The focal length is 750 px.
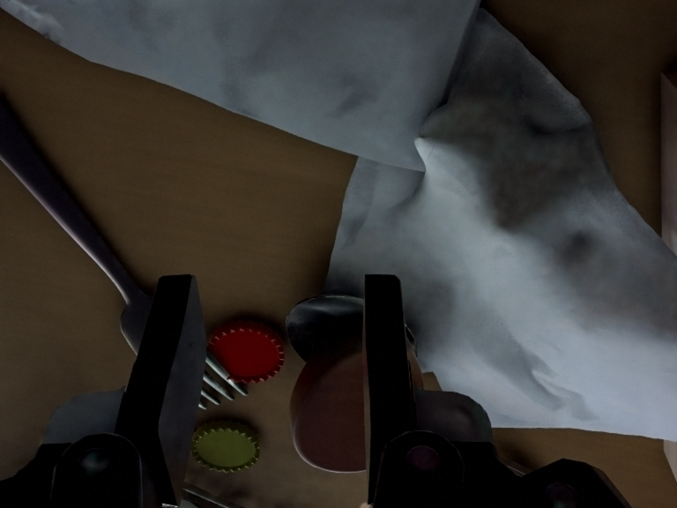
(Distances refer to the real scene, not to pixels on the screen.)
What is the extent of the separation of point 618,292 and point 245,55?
0.453 feet

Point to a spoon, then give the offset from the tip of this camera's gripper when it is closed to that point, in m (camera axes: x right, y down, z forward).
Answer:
(327, 308), offset (0.007, 0.011, 0.146)

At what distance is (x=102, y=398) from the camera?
0.121 m

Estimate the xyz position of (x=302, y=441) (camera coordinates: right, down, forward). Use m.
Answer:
(-0.014, 0.075, 0.301)

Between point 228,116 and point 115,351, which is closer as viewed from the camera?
point 228,116

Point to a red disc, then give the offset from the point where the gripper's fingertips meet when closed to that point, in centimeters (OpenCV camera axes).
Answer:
[256, 347], offset (-2.3, 2.9, 16.6)

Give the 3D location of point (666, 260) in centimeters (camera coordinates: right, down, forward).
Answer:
(9.7, 0.2, 22.2)

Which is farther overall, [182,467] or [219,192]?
[219,192]

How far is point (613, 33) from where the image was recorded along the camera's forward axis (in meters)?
0.238

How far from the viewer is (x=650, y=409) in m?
0.274

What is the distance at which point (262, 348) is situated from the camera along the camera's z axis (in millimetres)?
315

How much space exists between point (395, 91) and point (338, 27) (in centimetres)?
2.6

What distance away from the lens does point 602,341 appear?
244mm

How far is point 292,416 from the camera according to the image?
302mm

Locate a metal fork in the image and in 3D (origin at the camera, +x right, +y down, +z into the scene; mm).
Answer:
(10, 150), at (-113, -36, 259)

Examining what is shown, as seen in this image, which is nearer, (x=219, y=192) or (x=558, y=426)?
(x=219, y=192)

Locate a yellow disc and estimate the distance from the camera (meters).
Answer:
[226,453], 0.356 meters

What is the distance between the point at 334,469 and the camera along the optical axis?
0.313 metres

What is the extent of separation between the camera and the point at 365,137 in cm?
24.2

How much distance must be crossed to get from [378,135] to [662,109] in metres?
0.097

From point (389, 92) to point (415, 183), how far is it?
0.046m
